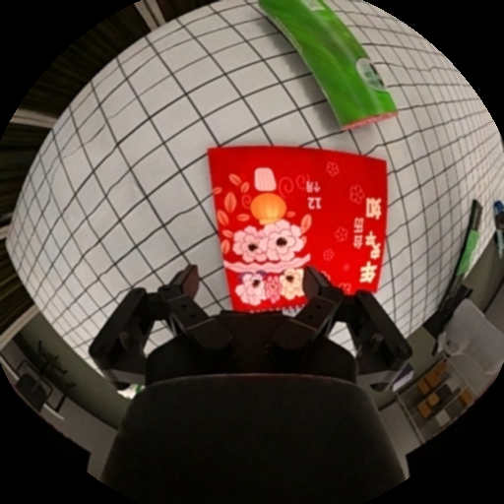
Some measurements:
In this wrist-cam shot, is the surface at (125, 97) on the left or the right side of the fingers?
Looks like left.
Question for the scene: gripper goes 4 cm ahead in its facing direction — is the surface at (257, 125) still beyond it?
Yes.
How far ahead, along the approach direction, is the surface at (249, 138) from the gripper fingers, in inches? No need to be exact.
2 in or so.
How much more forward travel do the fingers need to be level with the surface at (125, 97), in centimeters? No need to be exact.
Roughly 4 cm ahead of the tips.
